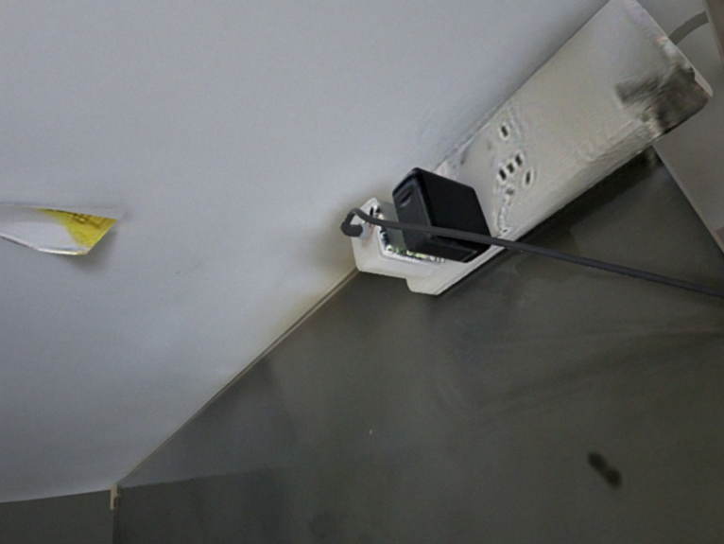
How far is the white power strip at column 656, row 86 away from the dark charging cable at column 381, row 223? No need to be exact. -> Roughly 6 inches
Work out whether the white power strip at column 656, row 86 or the spot at pixel column 29, row 237 is the more distant one. -> The spot at pixel column 29, row 237
What distance is the power strip cord at column 683, row 32 from the camera at? No need to be exact. -> Roughly 9 inches
Find the distance between the spot at pixel column 506, row 152 and the power strip cord at column 683, row 32. No need to be exact. -> Roughly 4 inches
How far off is the dark charging cable at column 381, row 223 from whoever took this picture? No need to be exact. -> Roughly 10 inches
depth check: the spot at pixel column 364, row 269 beyond the spot at pixel column 633, row 140? -> Yes
